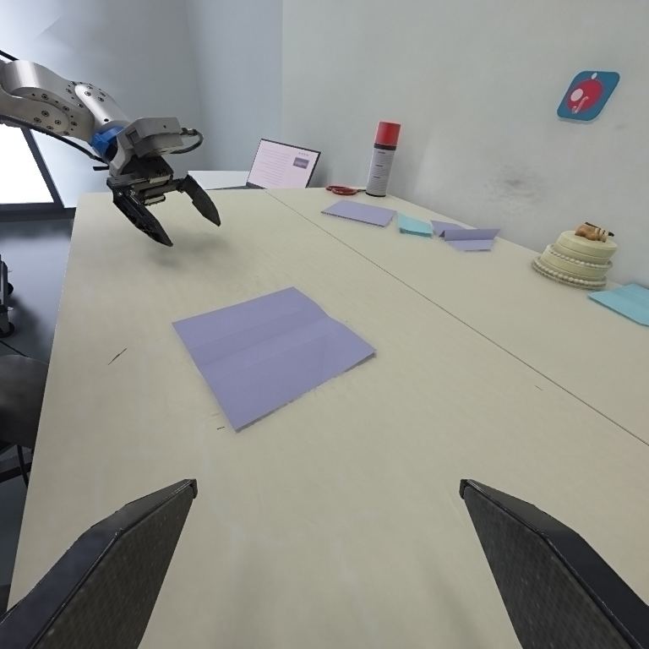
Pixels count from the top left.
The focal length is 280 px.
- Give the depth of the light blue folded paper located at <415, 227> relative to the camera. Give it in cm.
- 59.5 centimeters
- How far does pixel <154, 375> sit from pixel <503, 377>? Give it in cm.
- 31.4 centimeters
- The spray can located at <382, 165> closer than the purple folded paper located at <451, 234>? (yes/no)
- no
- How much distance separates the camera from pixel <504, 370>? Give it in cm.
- 27.7 centimeters
